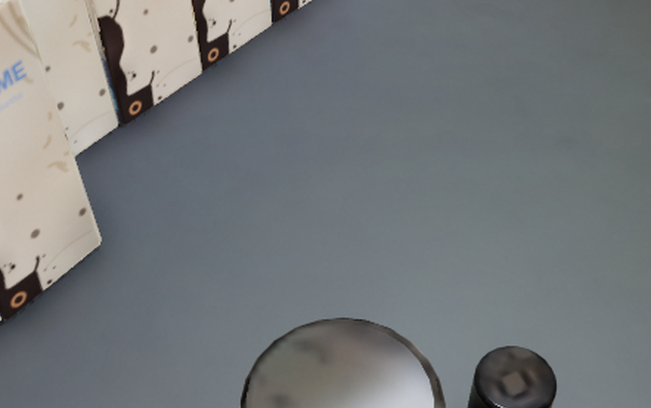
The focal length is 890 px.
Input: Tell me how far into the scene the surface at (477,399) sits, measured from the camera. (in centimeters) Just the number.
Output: 16.8
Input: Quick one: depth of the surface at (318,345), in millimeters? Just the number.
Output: 70
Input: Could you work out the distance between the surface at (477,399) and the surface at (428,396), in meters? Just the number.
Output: 0.106
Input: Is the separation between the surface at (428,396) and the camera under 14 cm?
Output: Yes.
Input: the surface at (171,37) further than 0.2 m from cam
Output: Yes.
